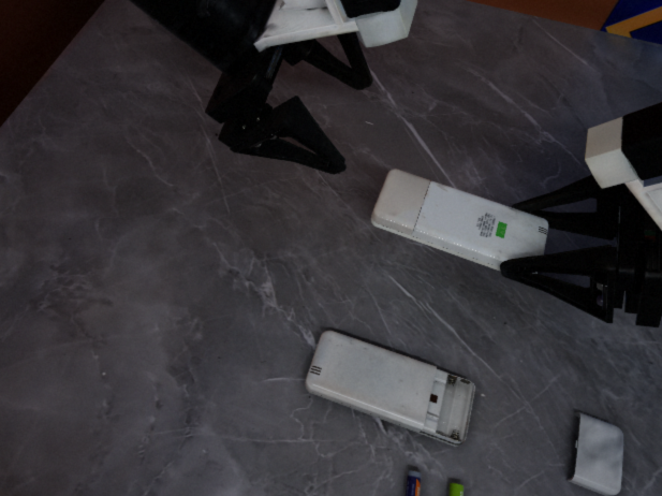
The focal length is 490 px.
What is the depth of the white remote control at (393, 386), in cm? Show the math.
True span ≈ 13.0 cm
Edge pixels: (313, 357), (469, 415)
Span in the image = √((469 − 313)² + (415 − 357)²) = 166 px
Distance from the camera = focal length × true span / span in the image = 490 × 13.0 / 166 = 38.4 cm
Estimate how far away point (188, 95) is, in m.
0.56
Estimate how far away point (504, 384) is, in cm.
40.4
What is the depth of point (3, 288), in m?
0.45
